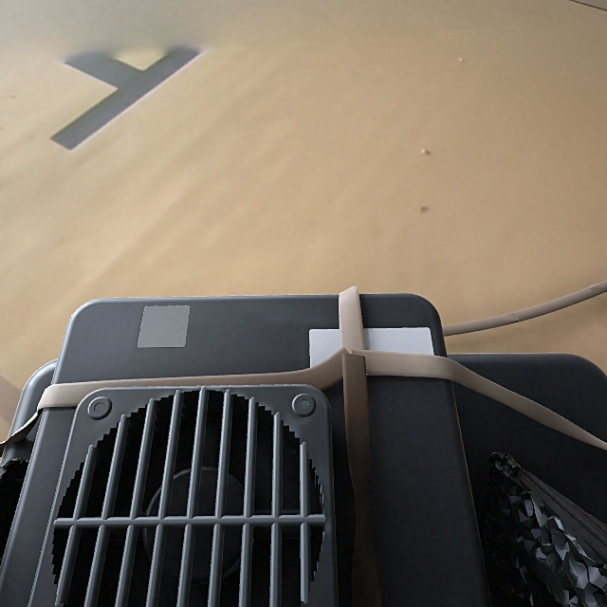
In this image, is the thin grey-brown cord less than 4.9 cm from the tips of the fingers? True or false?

false

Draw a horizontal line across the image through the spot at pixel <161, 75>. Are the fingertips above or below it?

below

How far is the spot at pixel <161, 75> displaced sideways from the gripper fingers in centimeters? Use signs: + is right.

-6.5

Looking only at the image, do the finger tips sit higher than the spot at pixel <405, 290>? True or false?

false

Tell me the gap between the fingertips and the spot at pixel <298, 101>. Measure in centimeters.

18.6

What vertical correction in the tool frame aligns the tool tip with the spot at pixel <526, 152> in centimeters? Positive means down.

-4.6

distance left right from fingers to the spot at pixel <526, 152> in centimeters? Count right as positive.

10.4

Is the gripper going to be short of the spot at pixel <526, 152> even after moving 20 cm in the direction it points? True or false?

false

